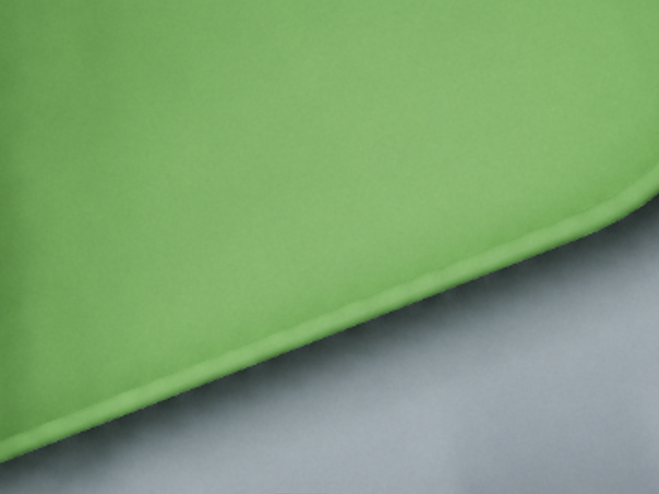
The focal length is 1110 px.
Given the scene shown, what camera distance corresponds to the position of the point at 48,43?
275mm

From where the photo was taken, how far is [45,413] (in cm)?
22.2

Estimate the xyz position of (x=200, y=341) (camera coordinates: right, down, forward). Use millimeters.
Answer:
(-24, 18, 213)

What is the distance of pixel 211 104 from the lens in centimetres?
24.1

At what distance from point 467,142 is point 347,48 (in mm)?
39

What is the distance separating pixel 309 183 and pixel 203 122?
1.31 inches

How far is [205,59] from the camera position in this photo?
24.8 cm

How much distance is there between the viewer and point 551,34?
208mm

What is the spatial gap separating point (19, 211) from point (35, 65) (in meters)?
0.04

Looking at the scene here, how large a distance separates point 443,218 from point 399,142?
2.1 cm

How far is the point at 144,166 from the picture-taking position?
0.24 meters

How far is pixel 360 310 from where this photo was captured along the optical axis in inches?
7.31

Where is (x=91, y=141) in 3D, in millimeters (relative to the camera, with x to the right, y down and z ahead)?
(-52, -23, 253)

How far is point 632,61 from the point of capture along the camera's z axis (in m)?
0.20

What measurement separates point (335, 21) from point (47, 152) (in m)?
0.07

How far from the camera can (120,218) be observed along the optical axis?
23.8cm

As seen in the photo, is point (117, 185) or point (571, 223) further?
point (117, 185)

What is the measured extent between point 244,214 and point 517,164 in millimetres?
57

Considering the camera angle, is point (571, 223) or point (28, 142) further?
point (28, 142)

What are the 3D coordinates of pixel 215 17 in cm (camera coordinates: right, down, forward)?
(-2.5, -5.1, 25.2)
